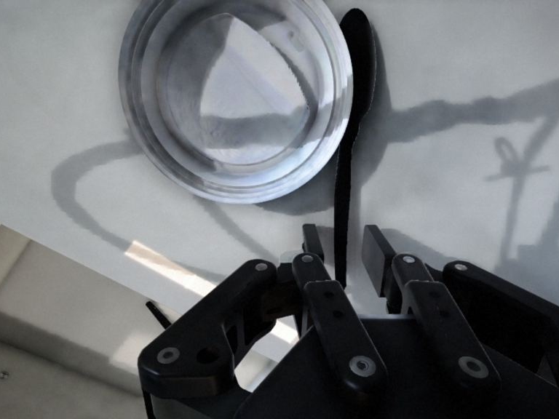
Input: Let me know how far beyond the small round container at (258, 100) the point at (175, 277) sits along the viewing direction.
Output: 1.1 in.
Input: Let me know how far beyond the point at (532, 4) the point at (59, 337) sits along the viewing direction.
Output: 7.7 in.
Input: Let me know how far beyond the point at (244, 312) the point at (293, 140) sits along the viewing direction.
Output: 1.1 in.
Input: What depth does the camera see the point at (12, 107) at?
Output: 5.4 in.
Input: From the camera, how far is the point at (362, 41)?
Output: 5.4 in.
